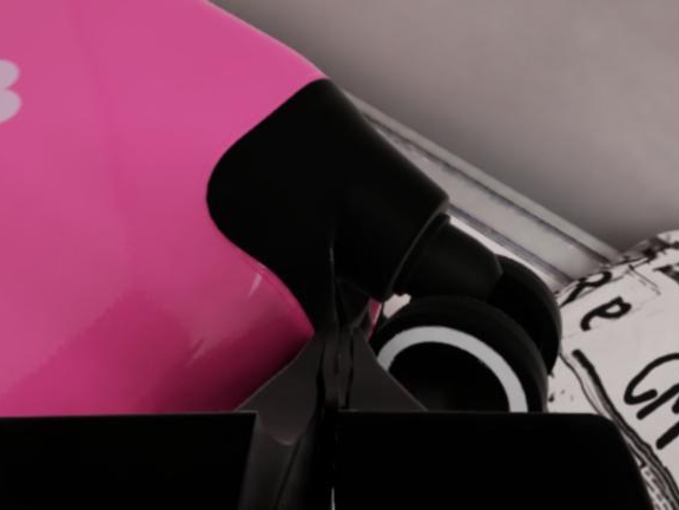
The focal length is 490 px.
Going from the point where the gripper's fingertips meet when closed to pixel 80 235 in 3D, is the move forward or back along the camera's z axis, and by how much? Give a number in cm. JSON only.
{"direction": "back", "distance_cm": 2.8}

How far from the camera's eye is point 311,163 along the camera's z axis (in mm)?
132

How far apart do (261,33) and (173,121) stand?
0.152ft

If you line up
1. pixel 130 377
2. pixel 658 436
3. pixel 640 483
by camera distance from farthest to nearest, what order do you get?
pixel 658 436
pixel 130 377
pixel 640 483

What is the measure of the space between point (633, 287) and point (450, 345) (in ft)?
0.73

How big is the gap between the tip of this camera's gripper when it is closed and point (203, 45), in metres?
0.09

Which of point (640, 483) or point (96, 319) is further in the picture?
point (96, 319)

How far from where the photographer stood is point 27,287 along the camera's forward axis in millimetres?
110

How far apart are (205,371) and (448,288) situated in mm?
69

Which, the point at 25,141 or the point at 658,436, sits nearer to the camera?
the point at 25,141

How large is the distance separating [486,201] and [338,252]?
0.27 metres

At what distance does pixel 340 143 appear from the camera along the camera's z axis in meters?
0.14

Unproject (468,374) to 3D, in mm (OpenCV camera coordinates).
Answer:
(35, 32, 131)

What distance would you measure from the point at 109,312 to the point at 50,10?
10.3 centimetres

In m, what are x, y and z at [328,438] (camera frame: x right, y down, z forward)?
(-0.002, 0.029, 0.079)

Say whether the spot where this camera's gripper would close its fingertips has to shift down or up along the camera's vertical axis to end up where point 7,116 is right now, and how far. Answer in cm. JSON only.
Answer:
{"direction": "up", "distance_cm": 5.5}

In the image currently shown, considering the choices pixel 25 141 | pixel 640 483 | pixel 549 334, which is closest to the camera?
pixel 640 483

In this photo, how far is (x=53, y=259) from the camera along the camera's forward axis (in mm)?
114

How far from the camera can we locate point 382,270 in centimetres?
13.8

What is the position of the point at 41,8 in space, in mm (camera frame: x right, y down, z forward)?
(-90, -74, 153)

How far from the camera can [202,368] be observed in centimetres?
10.9

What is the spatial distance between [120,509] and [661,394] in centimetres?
30.0

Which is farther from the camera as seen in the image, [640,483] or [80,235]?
[80,235]

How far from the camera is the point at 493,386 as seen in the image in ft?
0.42

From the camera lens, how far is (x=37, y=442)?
0.115ft

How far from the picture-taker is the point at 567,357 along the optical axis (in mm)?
273

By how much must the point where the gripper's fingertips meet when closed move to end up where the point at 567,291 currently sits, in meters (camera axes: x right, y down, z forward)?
(0.140, 0.003, 0.152)
